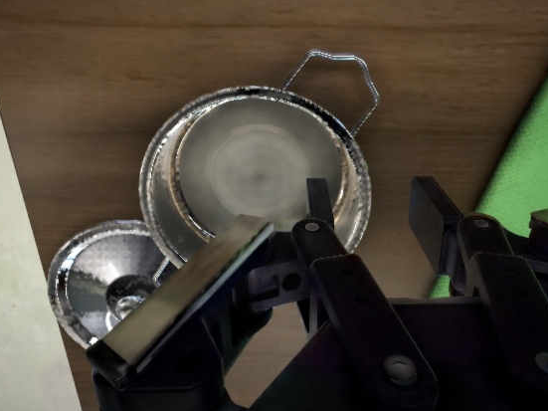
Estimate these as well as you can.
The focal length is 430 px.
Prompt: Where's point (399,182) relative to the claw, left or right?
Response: right

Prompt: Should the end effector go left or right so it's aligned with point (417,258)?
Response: right

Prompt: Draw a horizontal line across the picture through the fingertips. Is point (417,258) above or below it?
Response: below

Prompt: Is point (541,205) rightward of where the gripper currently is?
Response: yes

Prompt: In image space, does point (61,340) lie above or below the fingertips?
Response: below

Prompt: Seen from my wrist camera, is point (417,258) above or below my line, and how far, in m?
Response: down 0.054

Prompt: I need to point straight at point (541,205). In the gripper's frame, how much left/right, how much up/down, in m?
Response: right 0.092; down 0.020

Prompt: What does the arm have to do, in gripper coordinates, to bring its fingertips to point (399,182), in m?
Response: right 0.023; down 0.010; forward 0.038

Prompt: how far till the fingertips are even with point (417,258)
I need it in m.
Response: 0.037

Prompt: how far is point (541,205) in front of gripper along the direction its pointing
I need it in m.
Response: 0.032

